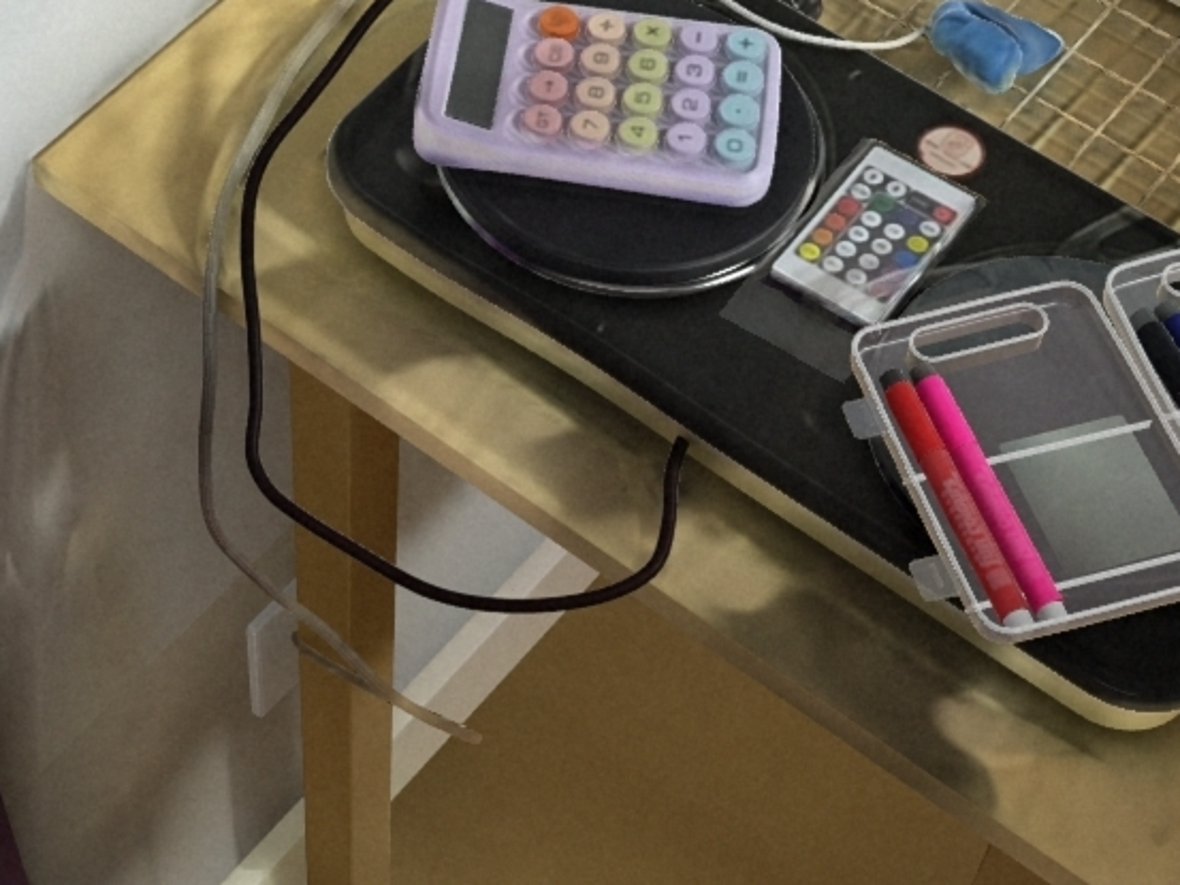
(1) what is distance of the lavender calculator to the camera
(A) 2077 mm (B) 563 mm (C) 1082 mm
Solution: C
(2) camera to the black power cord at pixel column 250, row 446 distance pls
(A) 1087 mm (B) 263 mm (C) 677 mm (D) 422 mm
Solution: A
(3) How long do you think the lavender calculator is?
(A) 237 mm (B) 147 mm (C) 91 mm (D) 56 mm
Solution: B
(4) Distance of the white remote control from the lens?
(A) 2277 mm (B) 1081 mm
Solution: B
